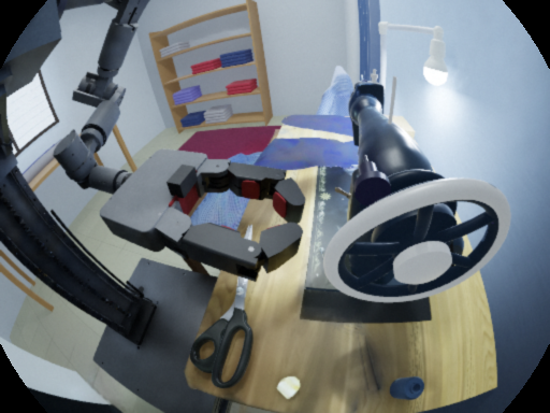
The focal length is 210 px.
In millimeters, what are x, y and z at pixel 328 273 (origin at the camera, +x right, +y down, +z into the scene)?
(38, 48, 142)

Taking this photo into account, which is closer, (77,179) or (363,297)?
(363,297)

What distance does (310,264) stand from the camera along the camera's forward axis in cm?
29.4

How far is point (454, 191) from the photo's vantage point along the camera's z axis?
7.3 cm

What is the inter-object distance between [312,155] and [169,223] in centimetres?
36.8

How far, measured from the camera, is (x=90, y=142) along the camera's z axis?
31.1 cm

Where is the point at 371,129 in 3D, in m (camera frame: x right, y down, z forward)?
(0.107, -0.086, 0.209)

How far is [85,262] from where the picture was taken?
392mm

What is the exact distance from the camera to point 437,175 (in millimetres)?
118

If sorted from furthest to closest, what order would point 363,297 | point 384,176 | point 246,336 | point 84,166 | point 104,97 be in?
point 104,97
point 84,166
point 246,336
point 363,297
point 384,176

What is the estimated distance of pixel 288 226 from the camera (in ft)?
0.800

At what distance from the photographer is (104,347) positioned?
18.69 inches

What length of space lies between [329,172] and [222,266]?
12.35 inches

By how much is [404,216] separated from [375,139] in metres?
0.103

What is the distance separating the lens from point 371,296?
164 millimetres

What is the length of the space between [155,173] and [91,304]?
50.2 centimetres

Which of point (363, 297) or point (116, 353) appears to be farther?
point (116, 353)
